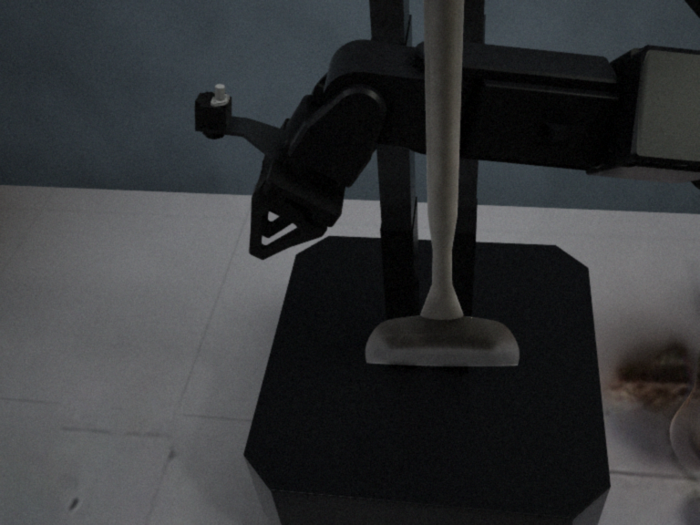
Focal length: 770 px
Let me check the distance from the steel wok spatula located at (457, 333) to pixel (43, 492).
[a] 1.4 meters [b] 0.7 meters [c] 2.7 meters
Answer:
[a] 1.4 meters
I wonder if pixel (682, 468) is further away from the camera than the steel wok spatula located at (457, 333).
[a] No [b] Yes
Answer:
[b] Yes
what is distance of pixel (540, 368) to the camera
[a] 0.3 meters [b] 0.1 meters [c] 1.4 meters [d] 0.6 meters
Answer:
[c] 1.4 meters
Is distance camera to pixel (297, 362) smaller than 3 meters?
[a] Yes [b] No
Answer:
[a] Yes
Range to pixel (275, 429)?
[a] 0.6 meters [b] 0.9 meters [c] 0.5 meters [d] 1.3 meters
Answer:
[d] 1.3 meters
